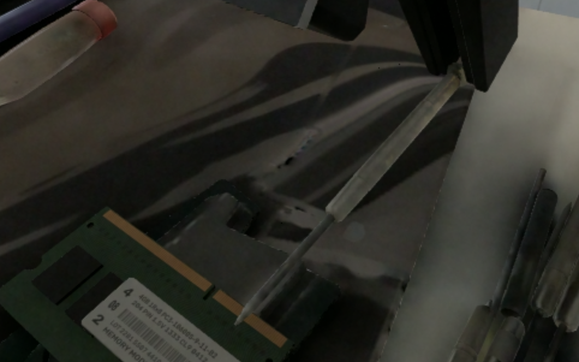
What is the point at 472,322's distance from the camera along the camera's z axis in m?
0.123

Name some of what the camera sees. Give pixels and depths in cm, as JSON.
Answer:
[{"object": "green memory module", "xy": [111, 336], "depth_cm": 13.2}, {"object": "screwdriver", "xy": [458, 75], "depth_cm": 14.5}]

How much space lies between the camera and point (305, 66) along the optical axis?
0.651 ft

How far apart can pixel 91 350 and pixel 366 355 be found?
0.060 metres

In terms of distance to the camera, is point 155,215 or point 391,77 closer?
point 155,215

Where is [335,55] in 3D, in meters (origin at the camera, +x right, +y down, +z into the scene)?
(0.018, -0.050, 0.200)

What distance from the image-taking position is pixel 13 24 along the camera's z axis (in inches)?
8.91

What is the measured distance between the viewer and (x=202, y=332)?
128 millimetres

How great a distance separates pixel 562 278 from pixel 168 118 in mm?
137

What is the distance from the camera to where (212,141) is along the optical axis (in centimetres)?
18.0

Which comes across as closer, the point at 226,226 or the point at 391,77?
the point at 226,226

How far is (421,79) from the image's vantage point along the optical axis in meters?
0.184

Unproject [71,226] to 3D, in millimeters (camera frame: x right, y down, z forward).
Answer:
(-59, 11, 168)

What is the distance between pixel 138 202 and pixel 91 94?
0.192 feet

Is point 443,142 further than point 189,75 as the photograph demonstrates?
No

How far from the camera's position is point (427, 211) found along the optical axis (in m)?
0.148

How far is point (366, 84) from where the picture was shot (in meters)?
0.187
